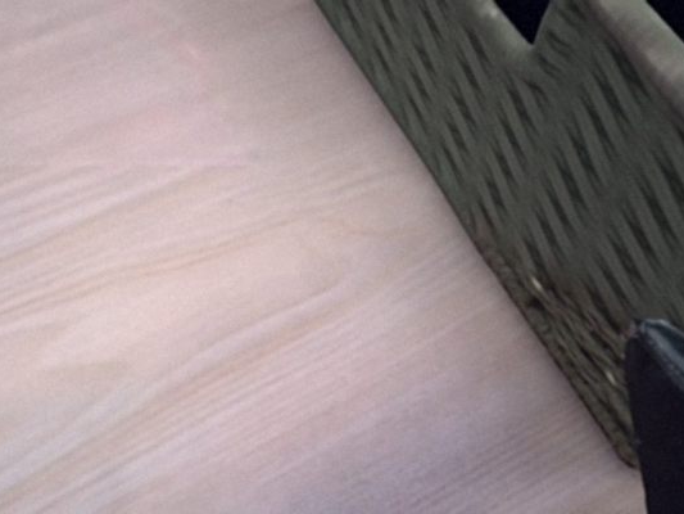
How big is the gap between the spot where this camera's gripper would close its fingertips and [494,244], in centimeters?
18.0

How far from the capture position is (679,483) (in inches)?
3.68

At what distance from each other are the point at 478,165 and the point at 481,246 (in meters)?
0.03

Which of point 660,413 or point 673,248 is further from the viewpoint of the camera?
point 673,248

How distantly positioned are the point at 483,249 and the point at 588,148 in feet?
0.25

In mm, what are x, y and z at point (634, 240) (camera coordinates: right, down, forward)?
(67, -4, 217)

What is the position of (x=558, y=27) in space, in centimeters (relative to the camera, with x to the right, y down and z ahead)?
(4.7, -5.0, 20.5)

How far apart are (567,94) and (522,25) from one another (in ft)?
0.32

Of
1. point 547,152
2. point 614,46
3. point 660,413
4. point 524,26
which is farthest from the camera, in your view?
point 524,26

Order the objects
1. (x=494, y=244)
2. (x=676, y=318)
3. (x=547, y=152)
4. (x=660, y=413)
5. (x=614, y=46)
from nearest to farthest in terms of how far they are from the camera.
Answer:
(x=660, y=413)
(x=614, y=46)
(x=676, y=318)
(x=547, y=152)
(x=494, y=244)

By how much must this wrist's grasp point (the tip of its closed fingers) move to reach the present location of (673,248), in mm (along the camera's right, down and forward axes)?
(78, -13, 90)

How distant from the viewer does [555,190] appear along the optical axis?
24.0 centimetres

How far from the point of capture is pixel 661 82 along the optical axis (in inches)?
7.09

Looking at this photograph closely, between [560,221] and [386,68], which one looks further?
[386,68]

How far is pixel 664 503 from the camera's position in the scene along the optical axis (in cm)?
9.7

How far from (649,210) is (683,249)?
12mm

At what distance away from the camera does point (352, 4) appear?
31.1cm

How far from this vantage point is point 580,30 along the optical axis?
0.20 meters

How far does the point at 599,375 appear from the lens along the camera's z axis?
260 mm

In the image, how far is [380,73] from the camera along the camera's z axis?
313 mm

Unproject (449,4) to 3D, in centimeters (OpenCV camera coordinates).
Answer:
(2.8, -6.7, 24.9)

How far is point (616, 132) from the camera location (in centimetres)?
20.5

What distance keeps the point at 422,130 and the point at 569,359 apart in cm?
8.6

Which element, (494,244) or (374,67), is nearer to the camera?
(494,244)

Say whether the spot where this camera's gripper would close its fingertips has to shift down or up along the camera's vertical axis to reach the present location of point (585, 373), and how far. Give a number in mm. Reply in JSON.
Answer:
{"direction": "down", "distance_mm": 21}
